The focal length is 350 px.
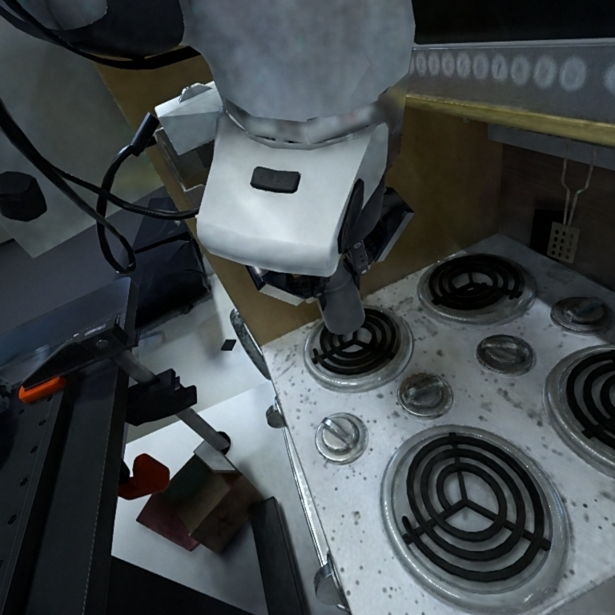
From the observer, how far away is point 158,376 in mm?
347

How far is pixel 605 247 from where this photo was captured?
374mm

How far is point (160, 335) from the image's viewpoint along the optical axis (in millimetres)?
1578

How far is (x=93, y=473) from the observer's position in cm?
24.0

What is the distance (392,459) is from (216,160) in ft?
0.93

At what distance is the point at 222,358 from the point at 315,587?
1091mm

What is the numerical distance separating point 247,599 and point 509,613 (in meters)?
0.73

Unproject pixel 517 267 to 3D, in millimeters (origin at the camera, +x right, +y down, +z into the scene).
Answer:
(262, -50, 440)

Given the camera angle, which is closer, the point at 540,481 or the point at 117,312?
the point at 540,481

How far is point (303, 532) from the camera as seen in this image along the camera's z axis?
823 mm

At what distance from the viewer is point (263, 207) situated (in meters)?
0.15

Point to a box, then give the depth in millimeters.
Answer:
(203,506), 793 millimeters

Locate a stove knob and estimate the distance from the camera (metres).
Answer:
[591,312], 0.363 metres

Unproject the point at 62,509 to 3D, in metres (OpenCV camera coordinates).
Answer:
(-0.157, 0.130, 0.227)

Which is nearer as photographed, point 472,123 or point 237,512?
point 472,123

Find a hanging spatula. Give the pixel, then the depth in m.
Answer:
(567, 238), 0.341 m

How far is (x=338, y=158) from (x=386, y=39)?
41 millimetres

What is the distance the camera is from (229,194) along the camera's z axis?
15.0cm

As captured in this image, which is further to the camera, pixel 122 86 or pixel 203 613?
pixel 203 613

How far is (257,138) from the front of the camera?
149mm
